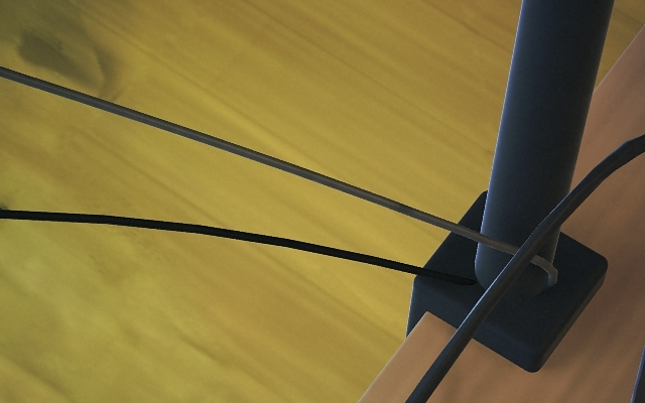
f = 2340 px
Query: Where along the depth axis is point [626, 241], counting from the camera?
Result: 37.4 in
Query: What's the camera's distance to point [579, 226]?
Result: 37.6 in
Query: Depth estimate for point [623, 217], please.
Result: 37.7 in
